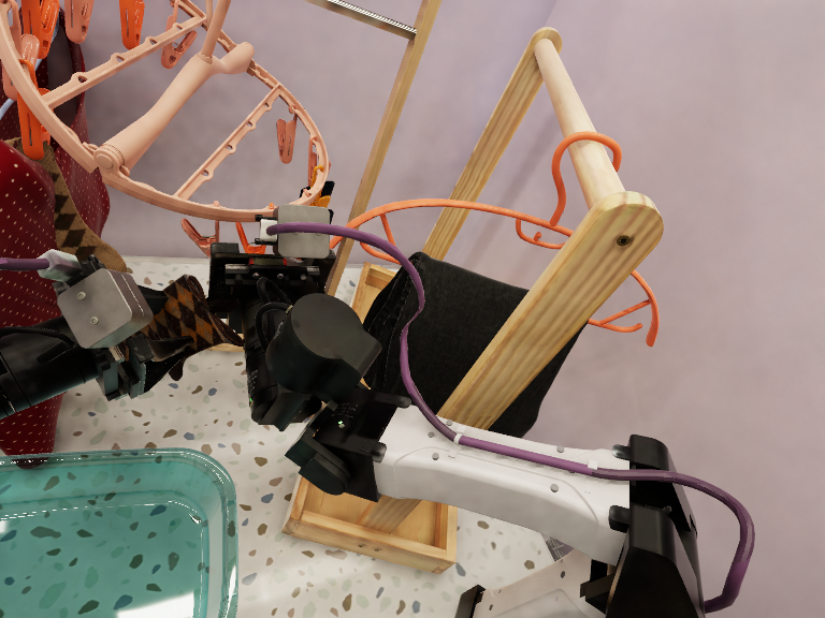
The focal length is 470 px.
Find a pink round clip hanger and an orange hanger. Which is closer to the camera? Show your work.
Pink round clip hanger: at (202, 68), depth ≈ 47.9 cm
Orange hanger: at (556, 156), depth ≈ 40.6 cm
Depths: 40.6 < 47.9
Closer: orange hanger
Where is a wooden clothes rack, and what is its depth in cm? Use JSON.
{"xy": [563, 285], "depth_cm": 33.7}
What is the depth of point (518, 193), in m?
0.897
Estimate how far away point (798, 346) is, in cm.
52.4
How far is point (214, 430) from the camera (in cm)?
70.0
